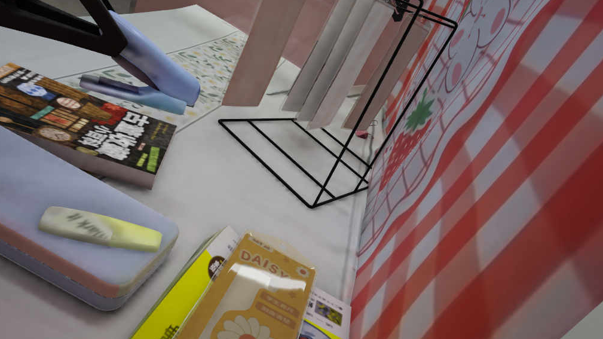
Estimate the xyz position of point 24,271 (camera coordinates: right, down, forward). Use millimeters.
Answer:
(-196, 72, 268)

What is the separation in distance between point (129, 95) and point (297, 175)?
326 millimetres

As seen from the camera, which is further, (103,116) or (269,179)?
(269,179)

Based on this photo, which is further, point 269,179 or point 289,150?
point 289,150

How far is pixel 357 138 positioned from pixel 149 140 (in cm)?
50.6

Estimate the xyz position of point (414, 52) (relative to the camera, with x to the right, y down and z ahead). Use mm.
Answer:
(208, -214, 693)

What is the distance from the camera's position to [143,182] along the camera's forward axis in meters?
0.391

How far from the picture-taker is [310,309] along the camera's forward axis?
0.346 m

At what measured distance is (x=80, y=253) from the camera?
0.263m

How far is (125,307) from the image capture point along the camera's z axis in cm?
28.0

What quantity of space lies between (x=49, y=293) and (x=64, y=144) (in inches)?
6.20

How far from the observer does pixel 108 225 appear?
0.934ft

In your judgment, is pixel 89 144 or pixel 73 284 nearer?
pixel 73 284

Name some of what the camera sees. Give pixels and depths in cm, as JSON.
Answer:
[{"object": "blue stapler", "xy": [143, 57], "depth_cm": 26.7}, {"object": "black wire display rack", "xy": [359, 121], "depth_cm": 46.5}, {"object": "flat rectangular packet", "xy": [276, 14], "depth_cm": 51.3}]

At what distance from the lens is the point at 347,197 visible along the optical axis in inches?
23.29

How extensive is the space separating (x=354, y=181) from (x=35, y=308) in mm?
488

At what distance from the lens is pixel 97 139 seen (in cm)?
39.7

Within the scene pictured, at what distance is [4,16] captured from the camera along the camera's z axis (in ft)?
0.702
